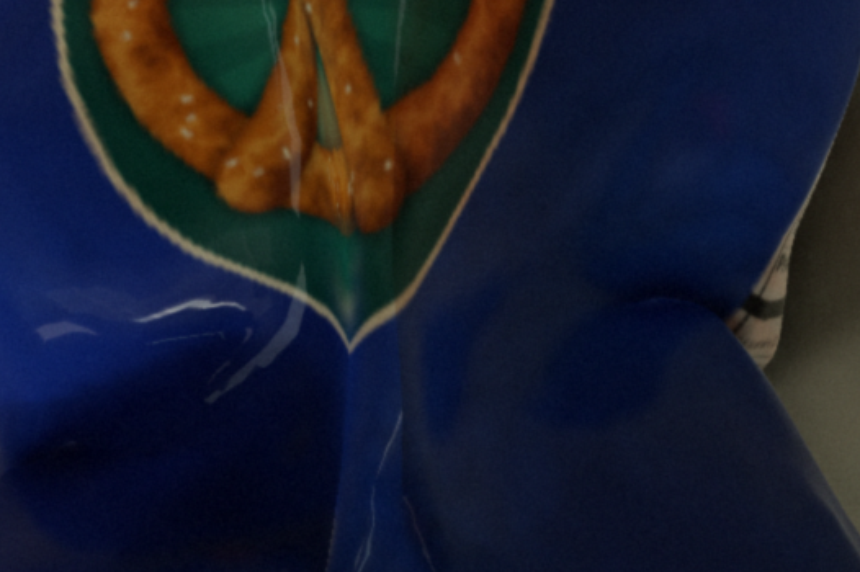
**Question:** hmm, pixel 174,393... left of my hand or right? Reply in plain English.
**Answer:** Pixel 174,393 is positioned to the gripper's left.

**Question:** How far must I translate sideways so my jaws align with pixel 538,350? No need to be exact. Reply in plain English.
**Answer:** The horizontal offset in the image from the tool tip to pixel 538,350 is 2 cm right.

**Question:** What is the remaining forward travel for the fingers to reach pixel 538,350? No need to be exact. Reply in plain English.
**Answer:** In the gripper's forward direction, the gap from the tips to pixel 538,350 measures 2 cm.

